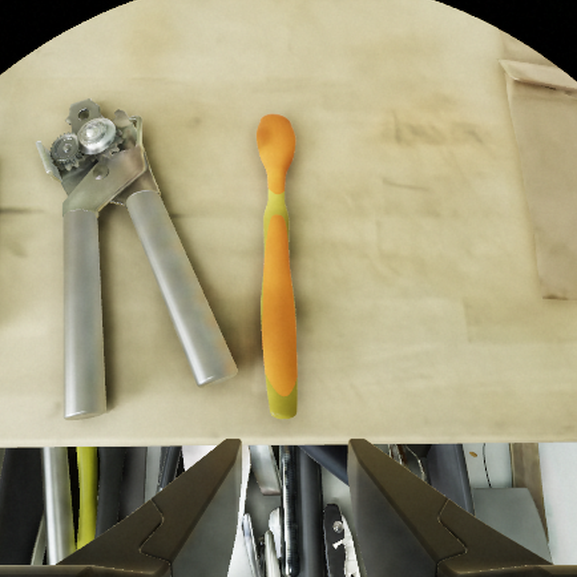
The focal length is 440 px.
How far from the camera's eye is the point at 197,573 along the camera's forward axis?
7.3 centimetres

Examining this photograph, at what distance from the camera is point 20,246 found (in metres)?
0.228

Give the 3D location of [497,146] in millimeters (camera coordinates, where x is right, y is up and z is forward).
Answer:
(119, 81, 252)

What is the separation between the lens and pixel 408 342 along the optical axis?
214 mm

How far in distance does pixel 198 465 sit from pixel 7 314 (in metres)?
0.172

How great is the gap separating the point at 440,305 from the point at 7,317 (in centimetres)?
21.3

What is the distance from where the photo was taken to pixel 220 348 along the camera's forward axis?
7.64 inches

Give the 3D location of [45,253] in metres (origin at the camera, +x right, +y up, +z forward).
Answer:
(-0.125, 0.018, 0.227)

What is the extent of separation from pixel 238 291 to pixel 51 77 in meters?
0.181

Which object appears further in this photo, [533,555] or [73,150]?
[73,150]

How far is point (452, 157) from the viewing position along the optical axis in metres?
0.249

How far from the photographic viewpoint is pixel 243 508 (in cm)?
33.8

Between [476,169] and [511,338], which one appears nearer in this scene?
[511,338]

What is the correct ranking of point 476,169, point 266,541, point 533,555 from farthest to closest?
point 266,541
point 476,169
point 533,555

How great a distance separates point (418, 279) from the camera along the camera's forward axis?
0.225 metres

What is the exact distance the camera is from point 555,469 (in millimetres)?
378

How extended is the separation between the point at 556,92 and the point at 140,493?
0.402 m

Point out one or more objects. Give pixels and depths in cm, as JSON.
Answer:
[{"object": "metal can opener", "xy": [88, 174], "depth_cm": 23.1}, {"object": "utensil", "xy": [262, 458], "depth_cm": 34.4}]
